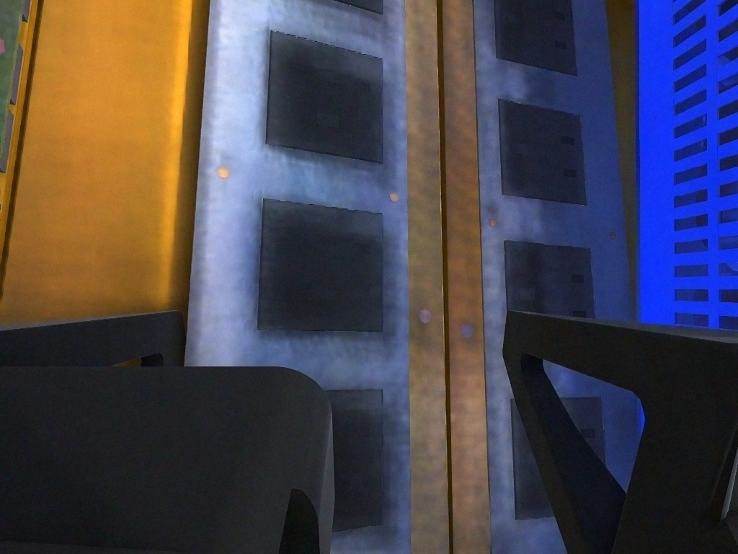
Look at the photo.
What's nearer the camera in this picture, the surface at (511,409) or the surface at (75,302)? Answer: The surface at (75,302)
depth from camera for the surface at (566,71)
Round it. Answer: Approx. 19 cm
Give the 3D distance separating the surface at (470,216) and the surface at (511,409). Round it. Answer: Approx. 7 cm
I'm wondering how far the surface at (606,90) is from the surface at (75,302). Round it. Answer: Approx. 22 cm
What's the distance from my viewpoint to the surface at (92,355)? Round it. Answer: Approx. 9 cm
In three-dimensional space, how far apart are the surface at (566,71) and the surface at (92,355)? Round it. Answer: Approx. 20 cm
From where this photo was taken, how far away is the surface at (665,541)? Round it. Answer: Approx. 6 cm
